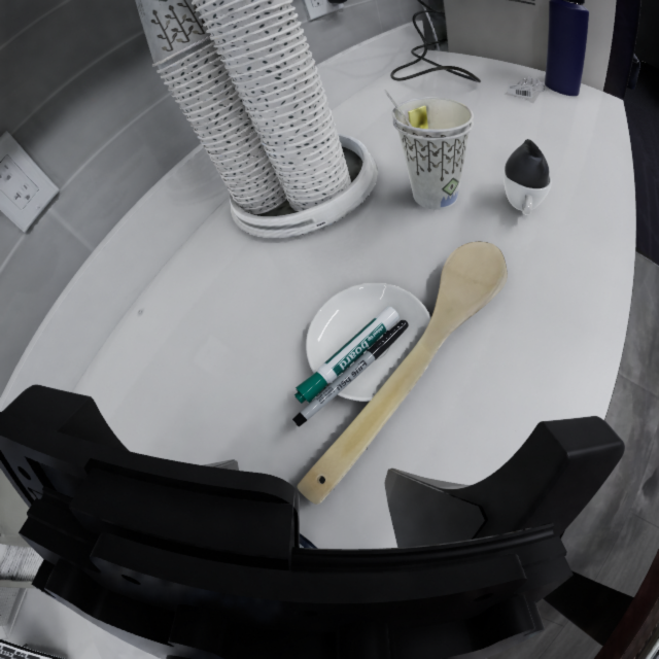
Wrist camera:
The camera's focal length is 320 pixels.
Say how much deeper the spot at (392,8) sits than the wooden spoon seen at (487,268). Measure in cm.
The spot at (392,8) sits 24.4cm further back.
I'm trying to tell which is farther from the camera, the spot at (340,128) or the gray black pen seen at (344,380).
Farther: the spot at (340,128)
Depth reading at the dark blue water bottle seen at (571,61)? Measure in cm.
About 38.3cm from the camera.
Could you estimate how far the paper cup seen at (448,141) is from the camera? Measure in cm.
Estimated at 27.6cm.
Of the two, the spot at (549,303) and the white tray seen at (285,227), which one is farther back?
The white tray seen at (285,227), it's more distant.
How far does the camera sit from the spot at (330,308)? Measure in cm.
About 32.6cm.
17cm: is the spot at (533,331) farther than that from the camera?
Yes.
